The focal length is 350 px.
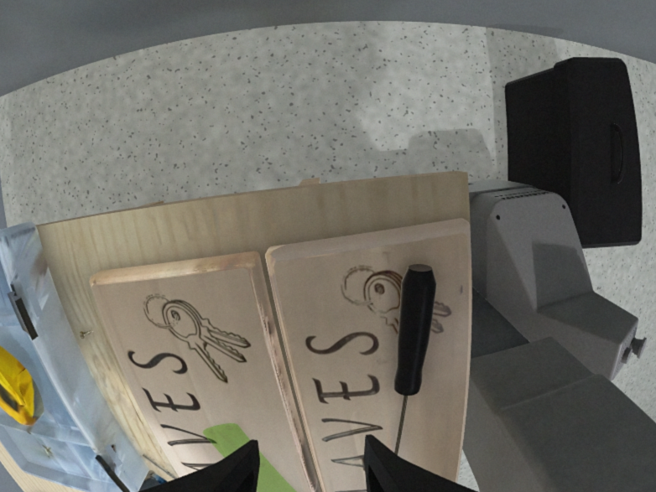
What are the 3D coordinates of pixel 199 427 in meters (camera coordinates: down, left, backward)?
(0.146, 0.101, -0.239)

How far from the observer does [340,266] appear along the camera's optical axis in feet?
0.671

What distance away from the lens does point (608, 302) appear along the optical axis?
1.741ft

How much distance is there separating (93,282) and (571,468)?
0.425 meters

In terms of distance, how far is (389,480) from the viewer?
86 mm

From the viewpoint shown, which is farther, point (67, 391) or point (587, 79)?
point (587, 79)

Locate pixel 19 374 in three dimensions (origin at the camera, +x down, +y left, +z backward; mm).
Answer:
(112, 248, -190)

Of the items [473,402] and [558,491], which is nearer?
[558,491]

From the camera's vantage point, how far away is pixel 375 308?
21.3cm

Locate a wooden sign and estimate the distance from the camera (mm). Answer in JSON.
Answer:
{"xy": [189, 384], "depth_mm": 227}

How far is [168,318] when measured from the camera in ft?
0.696

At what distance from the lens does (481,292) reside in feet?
2.449

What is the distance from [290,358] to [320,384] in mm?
29

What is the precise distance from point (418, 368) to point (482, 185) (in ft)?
2.494

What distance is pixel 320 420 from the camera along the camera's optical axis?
0.236 m

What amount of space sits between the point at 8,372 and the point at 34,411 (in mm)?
41

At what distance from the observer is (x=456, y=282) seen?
0.689 feet

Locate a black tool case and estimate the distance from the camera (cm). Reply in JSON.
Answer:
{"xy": [578, 139], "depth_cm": 63.3}

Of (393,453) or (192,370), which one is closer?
(393,453)
